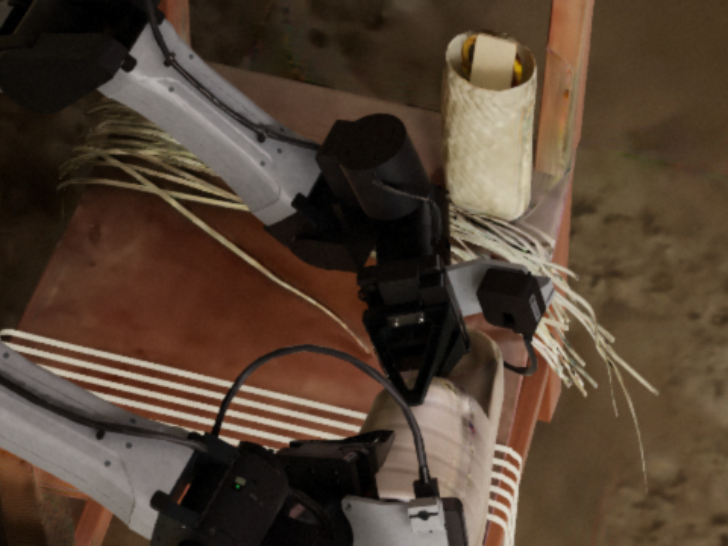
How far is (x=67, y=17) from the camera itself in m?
2.167

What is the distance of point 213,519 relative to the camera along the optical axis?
178.4 cm

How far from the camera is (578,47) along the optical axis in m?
2.352

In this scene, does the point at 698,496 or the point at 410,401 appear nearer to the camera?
the point at 410,401

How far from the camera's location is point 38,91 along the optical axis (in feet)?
7.110

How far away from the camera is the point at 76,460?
179.6 centimetres

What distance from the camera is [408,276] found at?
207.6cm

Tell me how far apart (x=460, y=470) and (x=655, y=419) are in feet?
2.707

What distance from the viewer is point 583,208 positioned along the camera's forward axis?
2973mm

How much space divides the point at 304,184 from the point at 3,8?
0.275 m

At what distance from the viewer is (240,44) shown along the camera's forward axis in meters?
3.112

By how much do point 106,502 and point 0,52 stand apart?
48.1 cm

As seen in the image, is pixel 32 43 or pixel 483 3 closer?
pixel 32 43

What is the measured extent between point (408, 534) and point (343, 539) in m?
0.045

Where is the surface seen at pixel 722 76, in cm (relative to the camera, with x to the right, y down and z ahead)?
(38.7, -21.2, 305.2)

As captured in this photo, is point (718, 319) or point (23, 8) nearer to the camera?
point (23, 8)

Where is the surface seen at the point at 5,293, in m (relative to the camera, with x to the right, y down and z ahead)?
(-0.372, 0.021, 2.952)
